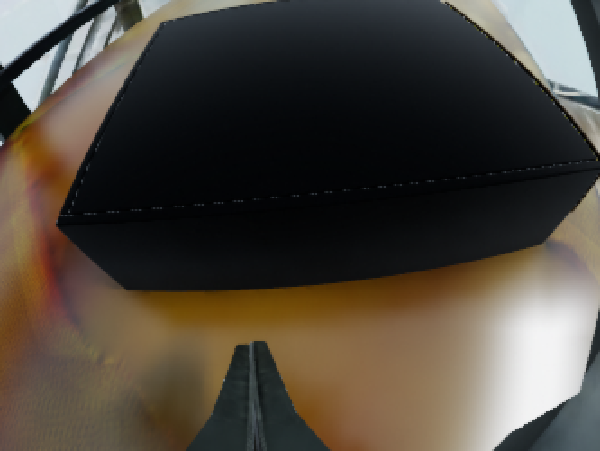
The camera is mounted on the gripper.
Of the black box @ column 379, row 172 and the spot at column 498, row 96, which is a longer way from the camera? spot at column 498, row 96
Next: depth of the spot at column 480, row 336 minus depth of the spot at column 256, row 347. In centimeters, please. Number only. 4.7
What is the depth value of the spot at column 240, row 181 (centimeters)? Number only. 10.9
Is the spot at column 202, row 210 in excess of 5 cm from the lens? Yes.
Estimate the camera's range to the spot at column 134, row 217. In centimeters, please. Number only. 10.2
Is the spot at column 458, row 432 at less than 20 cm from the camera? Yes.
